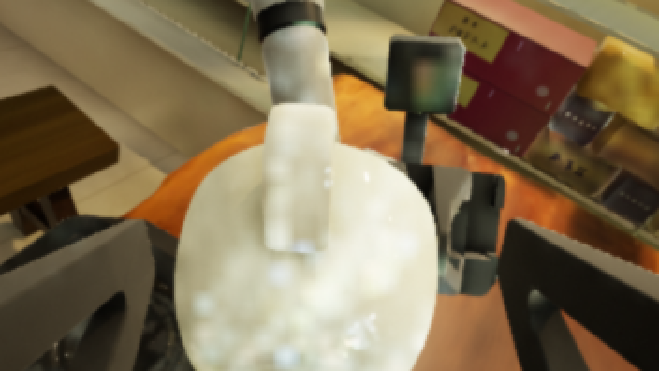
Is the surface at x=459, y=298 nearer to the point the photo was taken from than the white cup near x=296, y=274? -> no
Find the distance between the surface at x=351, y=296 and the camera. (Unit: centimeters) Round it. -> 14 cm
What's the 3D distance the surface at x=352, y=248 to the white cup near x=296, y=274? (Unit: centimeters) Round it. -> 2 cm
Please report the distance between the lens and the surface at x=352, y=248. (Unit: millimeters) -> 144 mm
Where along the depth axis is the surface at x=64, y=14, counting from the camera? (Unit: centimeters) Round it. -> 167 cm
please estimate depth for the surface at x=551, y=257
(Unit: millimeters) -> 79 mm
